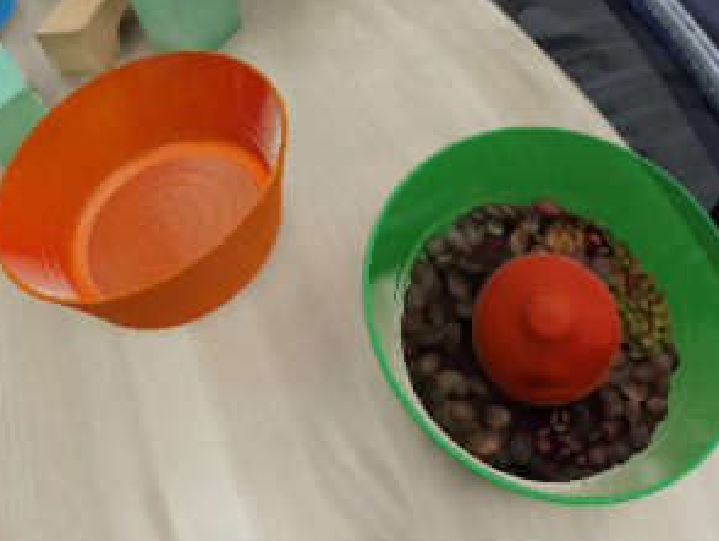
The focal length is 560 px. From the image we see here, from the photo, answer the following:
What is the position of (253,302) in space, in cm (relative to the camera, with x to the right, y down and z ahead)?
(-4.0, 1.2, 20.9)

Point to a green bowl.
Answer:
[480,179]

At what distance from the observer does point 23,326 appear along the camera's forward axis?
0.699 ft

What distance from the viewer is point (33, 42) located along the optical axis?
1.081 feet

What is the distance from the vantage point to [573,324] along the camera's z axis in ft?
0.438

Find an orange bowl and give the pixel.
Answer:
(118,201)

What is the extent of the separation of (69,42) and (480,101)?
22.2 centimetres

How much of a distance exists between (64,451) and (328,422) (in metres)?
0.104

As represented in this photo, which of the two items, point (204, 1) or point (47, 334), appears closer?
point (47, 334)

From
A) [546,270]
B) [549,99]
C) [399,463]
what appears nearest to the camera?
[546,270]

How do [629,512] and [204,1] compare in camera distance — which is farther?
[204,1]

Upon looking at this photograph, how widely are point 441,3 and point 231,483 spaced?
27.3 centimetres

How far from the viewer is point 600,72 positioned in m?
1.677

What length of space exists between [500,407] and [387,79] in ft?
0.564

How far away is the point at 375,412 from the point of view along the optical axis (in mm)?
184

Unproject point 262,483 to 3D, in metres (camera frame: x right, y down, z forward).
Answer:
(-0.032, 0.071, 0.174)

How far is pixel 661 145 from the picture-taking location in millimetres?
1512

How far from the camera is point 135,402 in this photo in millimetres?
192

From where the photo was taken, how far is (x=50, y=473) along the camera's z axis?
0.589ft
